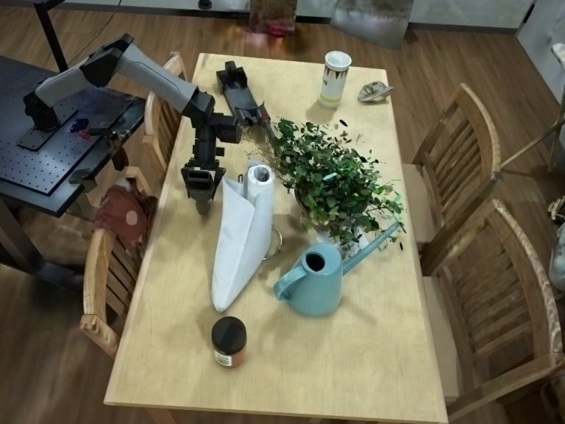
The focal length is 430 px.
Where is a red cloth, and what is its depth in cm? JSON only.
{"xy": [125, 207], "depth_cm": 106.6}
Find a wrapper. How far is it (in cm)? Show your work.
Position in the image: (365, 95)
Opposite edges: (357, 96), (391, 86)
Apparent size = √((391 − 357)² + (96 − 86)²) = 35 px
Physical size ≈ 12.7 cm
Distance from the camera = focal length × physical size / apparent size = 430 × 12.7 / 35 = 156.0 cm
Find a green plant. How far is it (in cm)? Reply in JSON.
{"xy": [321, 192], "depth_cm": 105.6}
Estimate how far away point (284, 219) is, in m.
1.232
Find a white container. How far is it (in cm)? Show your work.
Position in the image: (339, 74)
Opposite edges: (331, 108), (339, 51)
Apparent size = √((339 − 331)² + (108 − 51)²) = 58 px
Physical size ≈ 19.2 cm
Distance from the camera = focal length × physical size / apparent size = 430 × 19.2 / 58 = 142.3 cm
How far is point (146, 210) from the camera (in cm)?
115.5
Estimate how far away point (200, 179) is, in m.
1.074
